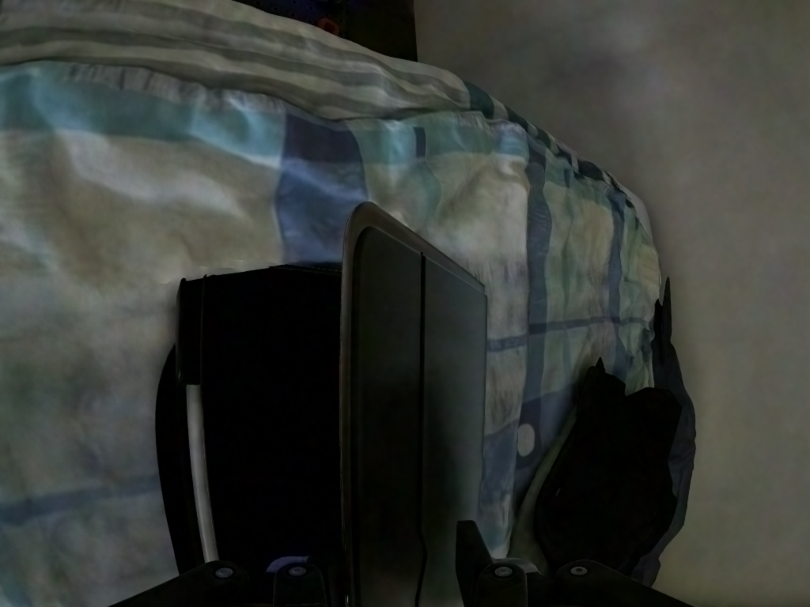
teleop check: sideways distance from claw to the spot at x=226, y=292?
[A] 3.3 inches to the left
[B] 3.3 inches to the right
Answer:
A
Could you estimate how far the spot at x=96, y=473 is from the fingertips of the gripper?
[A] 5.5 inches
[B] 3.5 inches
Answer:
A
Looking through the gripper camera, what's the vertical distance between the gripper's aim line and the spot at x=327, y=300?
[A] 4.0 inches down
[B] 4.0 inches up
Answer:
B
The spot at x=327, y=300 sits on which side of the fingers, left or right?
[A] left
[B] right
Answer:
A
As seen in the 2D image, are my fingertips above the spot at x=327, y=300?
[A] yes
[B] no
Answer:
B
